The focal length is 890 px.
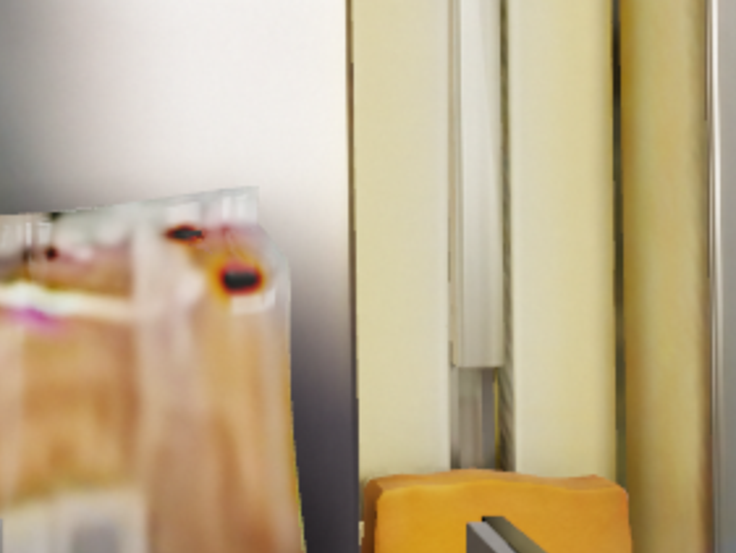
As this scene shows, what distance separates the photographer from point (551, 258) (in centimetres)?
27.2

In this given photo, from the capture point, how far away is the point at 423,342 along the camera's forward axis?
262 mm

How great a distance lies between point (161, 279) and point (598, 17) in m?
0.16

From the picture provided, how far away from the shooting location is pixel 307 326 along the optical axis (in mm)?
215

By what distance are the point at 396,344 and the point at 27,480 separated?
0.12 meters

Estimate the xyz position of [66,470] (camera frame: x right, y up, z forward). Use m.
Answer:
(-0.061, -0.040, 0.176)

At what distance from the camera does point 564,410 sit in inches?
10.86

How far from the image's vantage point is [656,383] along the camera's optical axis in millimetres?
268

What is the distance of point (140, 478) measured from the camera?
0.18m

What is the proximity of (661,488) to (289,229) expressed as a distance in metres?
0.13

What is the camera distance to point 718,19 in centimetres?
24.2

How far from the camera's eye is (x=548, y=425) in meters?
0.28

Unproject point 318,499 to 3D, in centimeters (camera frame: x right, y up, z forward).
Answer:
(-1.3, -5.3, 21.8)

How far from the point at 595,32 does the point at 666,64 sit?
2.5 centimetres

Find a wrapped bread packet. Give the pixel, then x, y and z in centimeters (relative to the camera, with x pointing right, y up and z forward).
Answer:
(61, 344), at (-6.3, -1.4, 17.7)
